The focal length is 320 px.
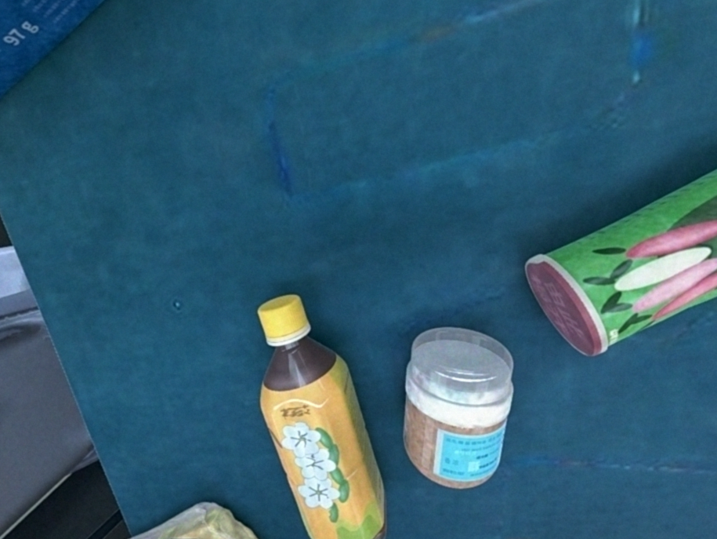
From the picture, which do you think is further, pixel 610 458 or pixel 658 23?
pixel 610 458

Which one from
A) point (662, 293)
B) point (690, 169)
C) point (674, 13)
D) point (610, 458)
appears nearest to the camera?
point (662, 293)

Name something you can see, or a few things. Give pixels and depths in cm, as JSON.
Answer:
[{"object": "clear jar", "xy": [433, 445], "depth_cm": 20.7}, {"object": "green chips can", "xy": [711, 242], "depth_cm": 16.5}, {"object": "tea bottle", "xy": [315, 380], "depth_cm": 21.4}]

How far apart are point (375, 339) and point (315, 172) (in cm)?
13.6

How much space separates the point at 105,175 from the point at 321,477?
0.880 ft

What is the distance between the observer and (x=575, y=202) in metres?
0.224

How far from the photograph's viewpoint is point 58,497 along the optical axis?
47.3 cm

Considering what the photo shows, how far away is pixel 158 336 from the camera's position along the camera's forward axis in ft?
0.899

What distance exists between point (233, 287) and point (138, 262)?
0.077 metres

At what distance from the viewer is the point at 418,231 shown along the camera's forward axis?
237mm

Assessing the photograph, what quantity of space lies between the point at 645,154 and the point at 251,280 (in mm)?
289

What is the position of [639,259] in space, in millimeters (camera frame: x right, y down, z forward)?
(151, -5, 173)

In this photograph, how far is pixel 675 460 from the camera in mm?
271

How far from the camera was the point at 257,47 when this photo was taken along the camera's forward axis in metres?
0.214

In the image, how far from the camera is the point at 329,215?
0.782ft

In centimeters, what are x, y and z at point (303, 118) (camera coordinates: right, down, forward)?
(-3.7, -10.3, 22.3)

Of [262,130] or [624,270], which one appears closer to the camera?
[624,270]

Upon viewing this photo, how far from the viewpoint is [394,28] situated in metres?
0.205
